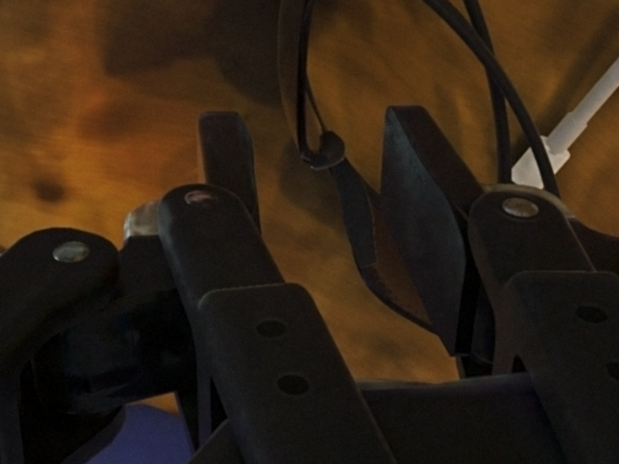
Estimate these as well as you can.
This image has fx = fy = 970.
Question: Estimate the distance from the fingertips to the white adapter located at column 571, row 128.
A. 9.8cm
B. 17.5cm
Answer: A

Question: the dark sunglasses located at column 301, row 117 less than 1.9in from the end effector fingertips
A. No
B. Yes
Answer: B

